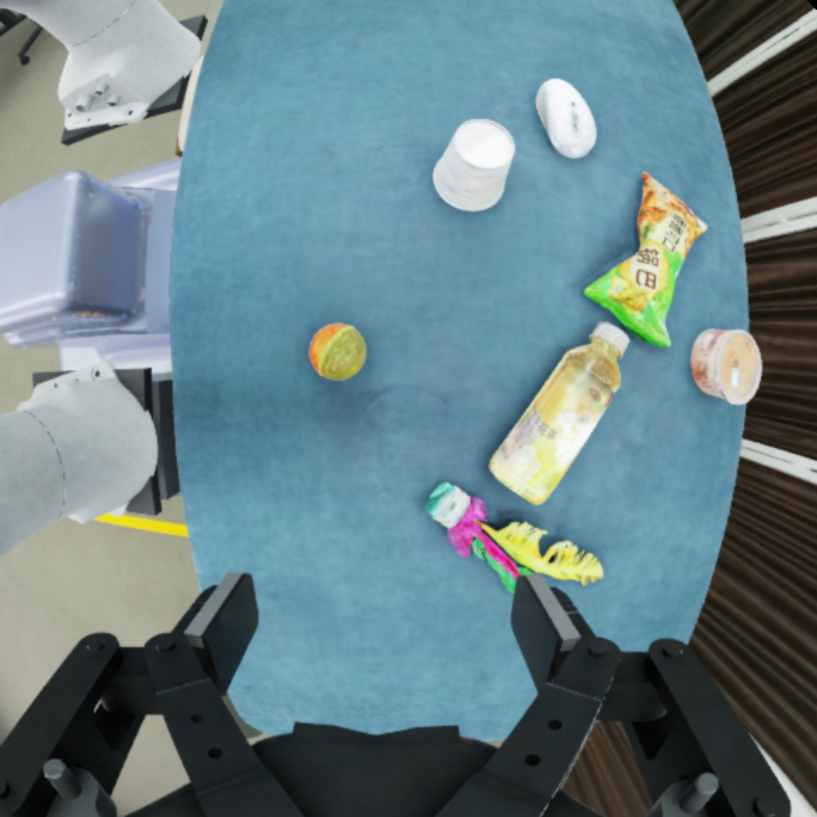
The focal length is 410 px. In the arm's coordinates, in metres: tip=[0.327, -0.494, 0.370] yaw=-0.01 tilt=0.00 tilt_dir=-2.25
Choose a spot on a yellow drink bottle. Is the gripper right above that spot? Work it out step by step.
Yellow drink bottle: pixel (550, 449)
Spot straight below the gripper: (391, 434)
Offset right in the image: about 0.146 m
Offset up in the image: about -0.003 m
Image right, in the arm's axes = (cos(yaw), sin(yaw)) = (cos(-0.01), sin(-0.01)) = (1.000, -0.010)
Image up, in the arm's axes = (-sin(yaw), cos(yaw)) = (0.010, 1.000)
Move = offset right * image right + offset up * image up = 0.146 * (1.000, -0.010) + (-0.003) * (0.010, 1.000) = (0.146, -0.004) m
Goal = tip + move = (0.327, -0.494) + (0.146, -0.004) = (0.473, -0.498) m
Length of the move = sqrt(0.146^2 + (-0.004)^2) = 0.146 m
Lined up (within 0.02 m)? 0.146 >= 0.02, so no
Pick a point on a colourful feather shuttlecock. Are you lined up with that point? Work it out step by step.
Colourful feather shuttlecock: pixel (452, 517)
Spot straight below the gripper: (391, 434)
Offset right in the image: about 0.060 m
Offset up in the image: about -0.075 m
Image right, in the arm's axes = (cos(yaw), sin(yaw)) = (cos(-0.01), sin(-0.01)) = (1.000, -0.010)
Image up, in the arm's axes = (-sin(yaw), cos(yaw)) = (0.010, 1.000)
Move = offset right * image right + offset up * image up = 0.060 * (1.000, -0.010) + (-0.075) * (0.010, 1.000) = (0.059, -0.076) m
Goal = tip + move = (0.327, -0.494) + (0.059, -0.076) = (0.386, -0.570) m
Length of the move = sqrt(0.059^2 + (-0.076)^2) = 0.096 m
Lined up (within 0.02 m)? 0.096 >= 0.02, so no
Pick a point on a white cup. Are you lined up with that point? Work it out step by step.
White cup: pixel (468, 183)
Spot straight below the gripper: (391, 434)
Offset right in the image: about 0.069 m
Offset up in the image: about 0.241 m
Image right, in the arm's axes = (cos(yaw), sin(yaw)) = (cos(-0.01), sin(-0.01)) = (1.000, -0.010)
Image up, in the arm's axes = (-sin(yaw), cos(yaw)) = (0.010, 1.000)
Move = offset right * image right + offset up * image up = 0.069 * (1.000, -0.010) + 0.241 * (0.010, 1.000) = (0.071, 0.240) m
Goal = tip + move = (0.327, -0.494) + (0.071, 0.240) = (0.398, -0.254) m
Length of the move = sqrt(0.071^2 + 0.240^2) = 0.250 m
Lined up (within 0.02 m)? 0.250 >= 0.02, so no
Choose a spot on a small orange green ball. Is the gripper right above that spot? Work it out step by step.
Small orange green ball: pixel (347, 354)
Spot straight below the gripper: (391, 434)
Offset right in the image: about -0.038 m
Offset up in the image: about 0.081 m
Image right, in the arm's axes = (cos(yaw), sin(yaw)) = (cos(-0.01), sin(-0.01)) = (1.000, -0.010)
Image up, in the arm's axes = (-sin(yaw), cos(yaw)) = (0.010, 1.000)
Move = offset right * image right + offset up * image up = -0.038 * (1.000, -0.010) + 0.081 * (0.010, 1.000) = (-0.037, 0.081) m
Goal = tip + move = (0.327, -0.494) + (-0.037, 0.081) = (0.290, -0.413) m
Length of the move = sqrt((-0.037)^2 + 0.081^2) = 0.089 m
Lined up (within 0.02 m)? 0.089 >= 0.02, so no
